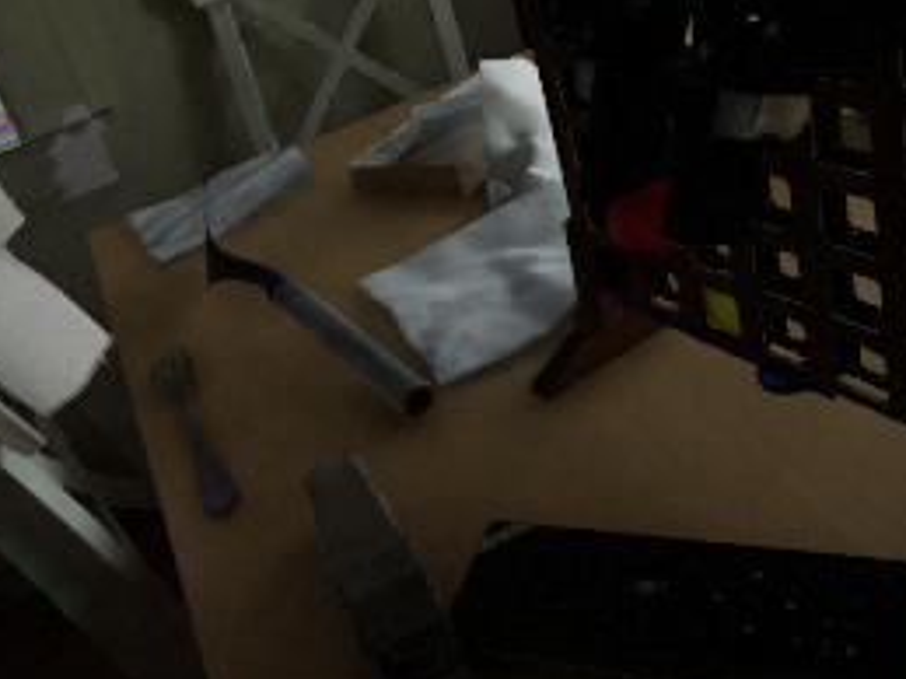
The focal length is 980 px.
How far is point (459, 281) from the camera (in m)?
0.650
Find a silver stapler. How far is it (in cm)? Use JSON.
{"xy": [383, 617], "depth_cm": 35.2}
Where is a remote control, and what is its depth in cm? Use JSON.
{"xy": [732, 610], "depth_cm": 34.1}
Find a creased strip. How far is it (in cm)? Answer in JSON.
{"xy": [159, 225], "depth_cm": 91.3}
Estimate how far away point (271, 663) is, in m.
0.420
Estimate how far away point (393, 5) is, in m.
1.678
